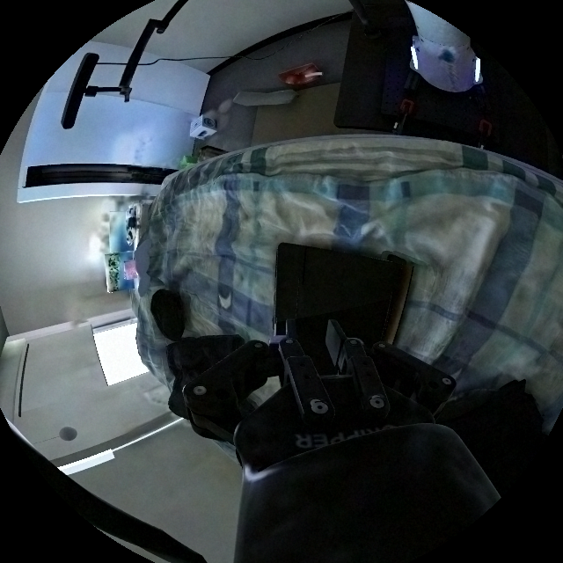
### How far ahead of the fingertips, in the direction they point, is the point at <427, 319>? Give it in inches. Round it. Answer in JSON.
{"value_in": 3}

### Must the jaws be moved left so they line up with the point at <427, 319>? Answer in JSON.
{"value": false}

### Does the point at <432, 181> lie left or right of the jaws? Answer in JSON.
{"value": "right"}

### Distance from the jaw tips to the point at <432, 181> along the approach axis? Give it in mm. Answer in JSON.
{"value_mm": 90}

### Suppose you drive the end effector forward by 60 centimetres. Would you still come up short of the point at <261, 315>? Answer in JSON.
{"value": false}

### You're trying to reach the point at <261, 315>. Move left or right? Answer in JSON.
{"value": "left"}

